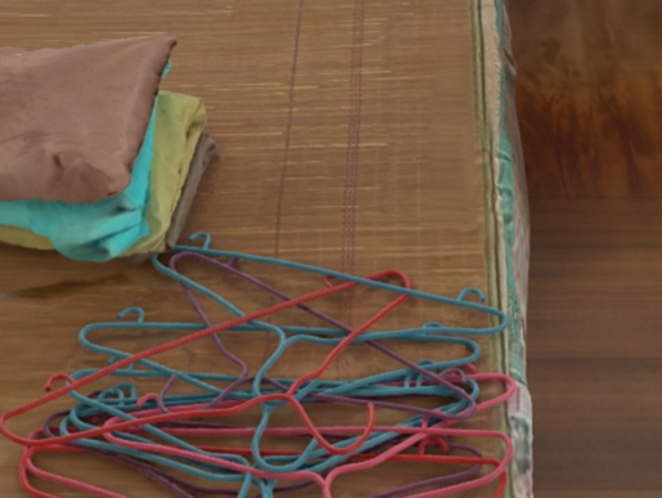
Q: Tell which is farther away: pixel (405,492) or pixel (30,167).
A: Pixel (30,167), it's more distant.
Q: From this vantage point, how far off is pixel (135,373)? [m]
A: I'd estimate 1.34 meters.
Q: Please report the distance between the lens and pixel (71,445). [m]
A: Around 1.29 meters.
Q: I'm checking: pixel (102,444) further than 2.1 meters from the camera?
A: no
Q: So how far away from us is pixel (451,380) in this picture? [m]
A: It's roughly 1.32 meters from the lens.
